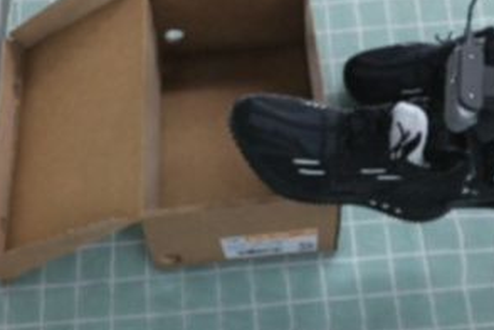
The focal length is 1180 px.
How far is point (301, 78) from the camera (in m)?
1.50
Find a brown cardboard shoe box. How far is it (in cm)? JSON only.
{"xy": [86, 103], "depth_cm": 140.6}
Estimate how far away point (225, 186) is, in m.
1.42
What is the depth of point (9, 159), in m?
1.44
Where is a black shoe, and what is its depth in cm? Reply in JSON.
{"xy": [311, 152], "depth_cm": 117.0}
